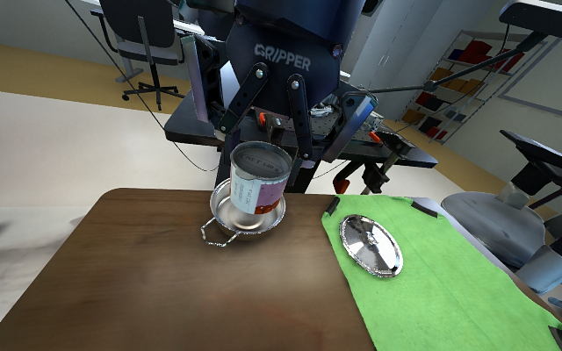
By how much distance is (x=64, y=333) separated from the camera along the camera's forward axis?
0.12 meters

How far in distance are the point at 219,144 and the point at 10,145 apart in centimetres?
180.7

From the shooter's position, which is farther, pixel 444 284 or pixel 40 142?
pixel 40 142

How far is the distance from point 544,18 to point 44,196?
1.87m

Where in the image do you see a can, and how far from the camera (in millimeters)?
(255,190), 158 millimeters

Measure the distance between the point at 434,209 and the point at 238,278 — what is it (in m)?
0.44

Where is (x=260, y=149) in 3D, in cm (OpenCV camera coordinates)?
(-2.5, -3.1, 19.7)

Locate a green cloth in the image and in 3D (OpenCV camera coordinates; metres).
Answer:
[431, 286], at (0.205, 0.151, 0.223)

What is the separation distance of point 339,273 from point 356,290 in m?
0.02

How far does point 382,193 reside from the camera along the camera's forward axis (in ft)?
5.32

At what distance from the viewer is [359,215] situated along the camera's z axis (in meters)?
0.28

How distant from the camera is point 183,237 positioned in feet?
0.63

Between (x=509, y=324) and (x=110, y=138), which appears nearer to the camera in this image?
(x=509, y=324)

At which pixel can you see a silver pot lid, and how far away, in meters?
(385,262), 0.230 meters

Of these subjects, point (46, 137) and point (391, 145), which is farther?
point (46, 137)

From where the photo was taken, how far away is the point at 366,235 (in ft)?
0.84

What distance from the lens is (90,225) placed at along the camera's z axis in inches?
7.06

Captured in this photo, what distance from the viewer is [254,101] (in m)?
0.13

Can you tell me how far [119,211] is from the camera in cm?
19.8

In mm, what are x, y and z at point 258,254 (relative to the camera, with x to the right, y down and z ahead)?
(-27, 96, 200)
